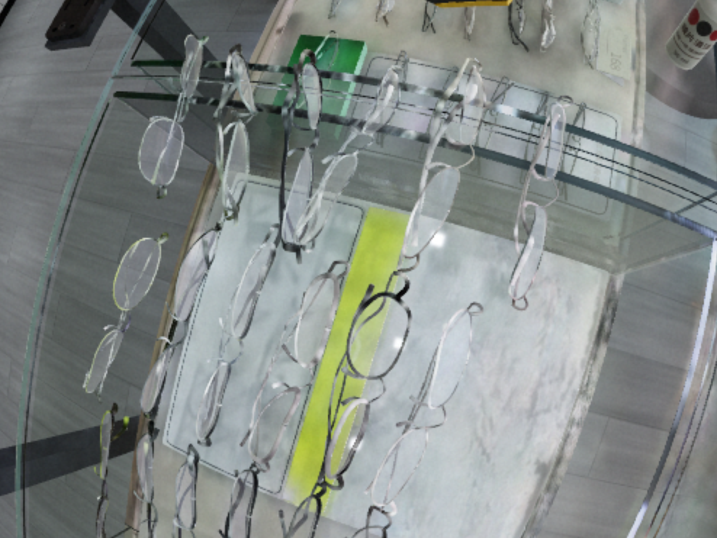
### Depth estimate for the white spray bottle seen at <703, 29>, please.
About 0.194 m

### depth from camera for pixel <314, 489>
About 0.247 m

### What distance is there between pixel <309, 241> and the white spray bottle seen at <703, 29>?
About 0.309 m

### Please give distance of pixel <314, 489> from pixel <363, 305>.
About 0.125 m

